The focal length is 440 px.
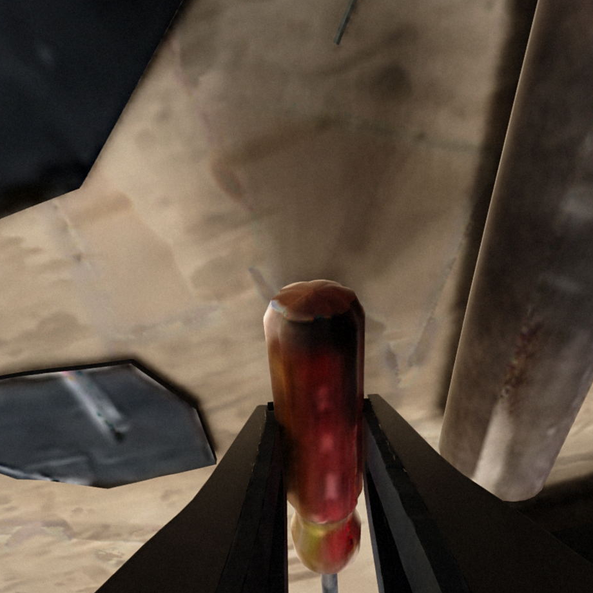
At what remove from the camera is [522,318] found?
0.093 metres

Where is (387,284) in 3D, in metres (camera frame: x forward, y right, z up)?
(0.118, 0.024, 0.003)

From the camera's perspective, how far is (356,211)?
0.108m

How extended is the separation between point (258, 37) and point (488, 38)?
1.88 inches

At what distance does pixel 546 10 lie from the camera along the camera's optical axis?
0.074m

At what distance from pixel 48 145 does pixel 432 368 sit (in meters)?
0.117

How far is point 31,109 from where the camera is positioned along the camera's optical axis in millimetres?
91

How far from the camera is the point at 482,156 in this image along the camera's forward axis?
102mm

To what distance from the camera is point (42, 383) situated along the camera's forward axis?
4.96 inches

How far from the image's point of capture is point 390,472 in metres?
0.063

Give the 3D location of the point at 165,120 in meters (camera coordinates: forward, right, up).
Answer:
(0.096, -0.029, 0.039)

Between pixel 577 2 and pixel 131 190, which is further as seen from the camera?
pixel 131 190

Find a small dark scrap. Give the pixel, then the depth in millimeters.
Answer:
(142, 425), 136 millimeters

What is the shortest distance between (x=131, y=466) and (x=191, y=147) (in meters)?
0.105

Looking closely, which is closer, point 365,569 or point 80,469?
point 80,469

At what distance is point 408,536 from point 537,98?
7.5 cm

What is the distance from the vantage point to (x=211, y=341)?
0.125m

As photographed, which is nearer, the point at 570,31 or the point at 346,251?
the point at 570,31

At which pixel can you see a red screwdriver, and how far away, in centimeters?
(305, 414), 7.9 centimeters
